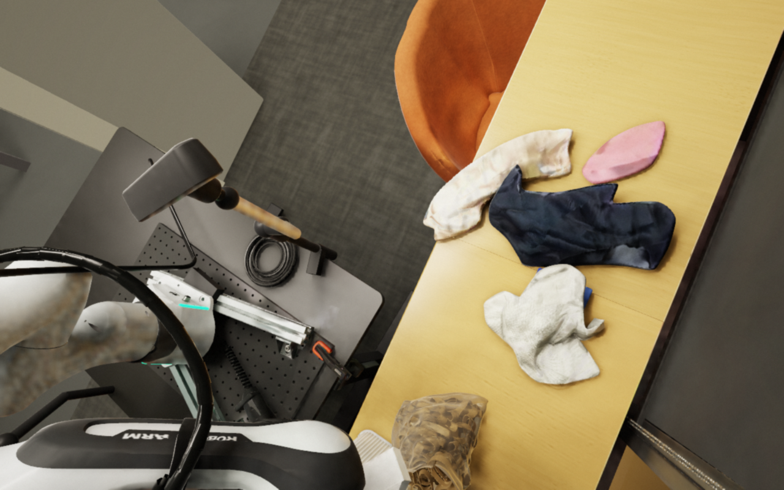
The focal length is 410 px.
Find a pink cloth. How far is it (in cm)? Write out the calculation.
Pixel: (610, 167)
Endpoints: (617, 134), (635, 173)
Span in pixels = √((635 - 617)² + (173 - 134)²) = 43 px
Real span ≈ 9.0 cm
Depth = focal length · real span / span in pixels = 410 · 9.0 / 43 = 85.8 cm
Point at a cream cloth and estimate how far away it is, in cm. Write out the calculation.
Pixel: (451, 203)
Endpoints: (423, 223), (572, 136)
Span in pixels = √((572 - 423)² + (223 - 136)²) = 173 px
Real span ≈ 35.5 cm
Depth = focal length · real span / span in pixels = 410 · 35.5 / 173 = 84.1 cm
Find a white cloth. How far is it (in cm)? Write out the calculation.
Pixel: (558, 358)
Endpoints: (527, 285), (579, 380)
Span in pixels = √((579 - 527)² + (380 - 285)²) = 108 px
Real span ≈ 19.8 cm
Depth = focal length · real span / span in pixels = 410 · 19.8 / 108 = 75.2 cm
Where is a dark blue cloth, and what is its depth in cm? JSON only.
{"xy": [576, 217], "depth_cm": 78.3}
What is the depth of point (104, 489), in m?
0.283
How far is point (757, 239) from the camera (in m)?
0.642
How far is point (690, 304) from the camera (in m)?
0.795
